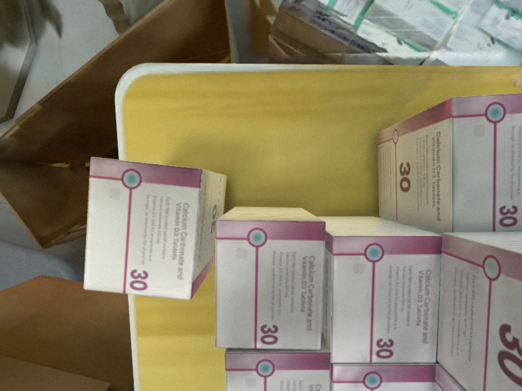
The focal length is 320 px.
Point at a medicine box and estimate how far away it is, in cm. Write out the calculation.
Location: (149, 216)
Endpoints: (145, 295), (159, 164)
Apparent span = √((159 − 145)² + (295 − 164)²) = 132 px
Real span ≈ 6.1 cm
Depth = focal length × real span / apparent span = 320 × 6.1 / 132 = 14.8 cm
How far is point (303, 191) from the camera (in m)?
0.238
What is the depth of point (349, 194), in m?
0.238
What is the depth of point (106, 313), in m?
0.430
